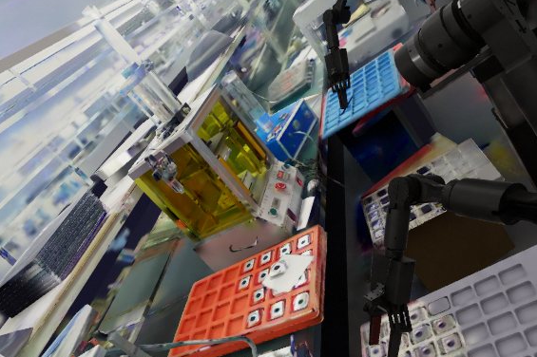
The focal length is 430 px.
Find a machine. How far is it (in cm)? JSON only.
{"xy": [232, 210], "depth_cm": 141.8}
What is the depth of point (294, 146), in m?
1.874
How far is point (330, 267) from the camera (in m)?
2.267
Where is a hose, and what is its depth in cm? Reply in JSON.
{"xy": [160, 347], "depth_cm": 87.7}
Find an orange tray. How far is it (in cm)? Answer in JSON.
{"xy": [217, 310], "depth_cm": 132.0}
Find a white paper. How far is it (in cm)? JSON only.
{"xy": [282, 284], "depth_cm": 117.5}
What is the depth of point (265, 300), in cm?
117.7
